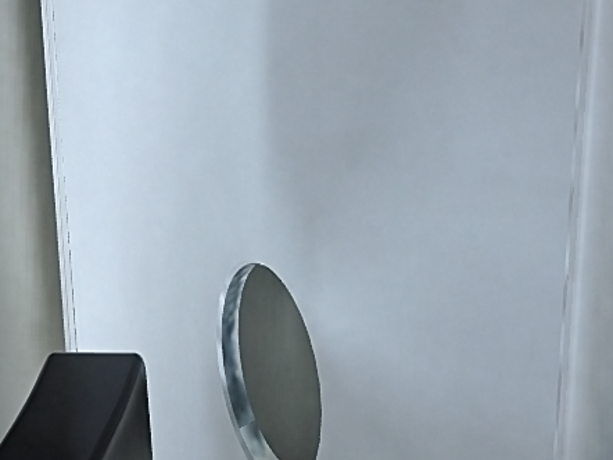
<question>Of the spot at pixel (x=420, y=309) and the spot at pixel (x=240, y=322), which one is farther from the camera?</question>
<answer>spot at pixel (x=240, y=322)</answer>
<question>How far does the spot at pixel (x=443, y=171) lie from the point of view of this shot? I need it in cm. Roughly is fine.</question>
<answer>10</answer>
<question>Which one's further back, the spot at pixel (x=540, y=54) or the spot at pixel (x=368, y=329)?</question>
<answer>spot at pixel (x=368, y=329)</answer>
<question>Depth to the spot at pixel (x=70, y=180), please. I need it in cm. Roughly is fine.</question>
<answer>17</answer>
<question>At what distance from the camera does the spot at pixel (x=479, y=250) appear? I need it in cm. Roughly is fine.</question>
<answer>10</answer>
